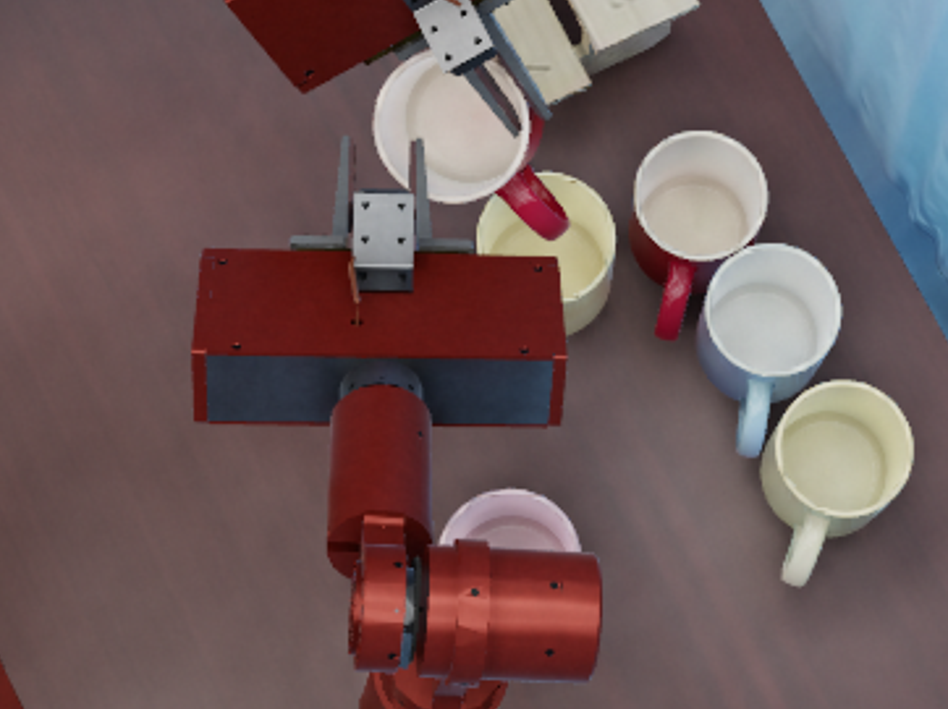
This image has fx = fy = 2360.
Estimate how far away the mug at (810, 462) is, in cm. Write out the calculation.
Physical span ≈ 7.8 cm
Edges: (775, 428), (869, 521)
Apparent span = √((869 - 775)² + (521 - 428)²) = 132 px
Distance = focal length × physical span / apparent span = 2360 × 7.8 / 132 = 139.5 cm
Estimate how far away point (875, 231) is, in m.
1.512
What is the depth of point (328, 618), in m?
1.421
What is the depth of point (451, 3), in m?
1.121
